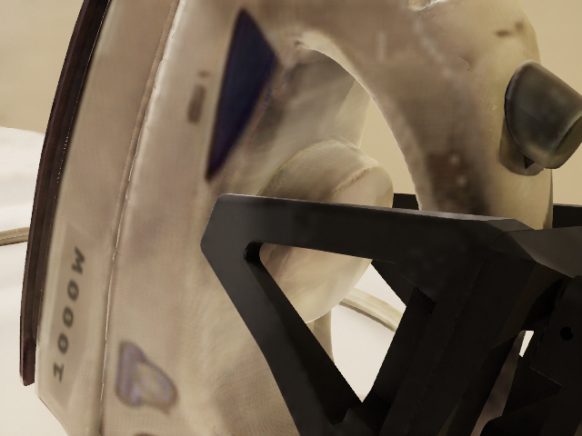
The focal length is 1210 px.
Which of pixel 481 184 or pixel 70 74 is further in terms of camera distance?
pixel 70 74

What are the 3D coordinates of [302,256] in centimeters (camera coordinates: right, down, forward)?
(0.3, 0.9, 29.4)

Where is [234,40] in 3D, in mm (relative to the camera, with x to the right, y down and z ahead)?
(-13, -40, 269)

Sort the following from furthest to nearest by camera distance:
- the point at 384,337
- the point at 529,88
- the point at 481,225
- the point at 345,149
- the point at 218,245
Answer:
the point at 384,337 > the point at 345,149 > the point at 218,245 > the point at 529,88 > the point at 481,225

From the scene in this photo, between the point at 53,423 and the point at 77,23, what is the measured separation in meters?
0.187

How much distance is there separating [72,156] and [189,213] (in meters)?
0.033

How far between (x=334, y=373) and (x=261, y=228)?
0.036 m

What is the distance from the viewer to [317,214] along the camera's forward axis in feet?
0.848

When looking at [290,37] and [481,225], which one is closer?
[481,225]

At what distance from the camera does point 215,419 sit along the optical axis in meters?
0.330

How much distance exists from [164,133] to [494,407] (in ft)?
0.334

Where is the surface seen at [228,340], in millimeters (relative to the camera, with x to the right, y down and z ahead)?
(-17, 33, 323)

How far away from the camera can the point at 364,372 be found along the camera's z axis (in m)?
0.444

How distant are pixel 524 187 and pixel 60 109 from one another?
114 mm

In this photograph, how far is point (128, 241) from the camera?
0.988 feet

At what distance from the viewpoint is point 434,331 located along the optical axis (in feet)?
0.746

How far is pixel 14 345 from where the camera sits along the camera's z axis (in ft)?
1.527

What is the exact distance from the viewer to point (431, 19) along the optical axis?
245mm

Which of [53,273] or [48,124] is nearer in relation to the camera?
[48,124]

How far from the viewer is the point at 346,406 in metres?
0.256

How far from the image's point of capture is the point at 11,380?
1.465 feet

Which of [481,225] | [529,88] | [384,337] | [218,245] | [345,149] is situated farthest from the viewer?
[384,337]

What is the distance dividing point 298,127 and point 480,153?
0.178 ft
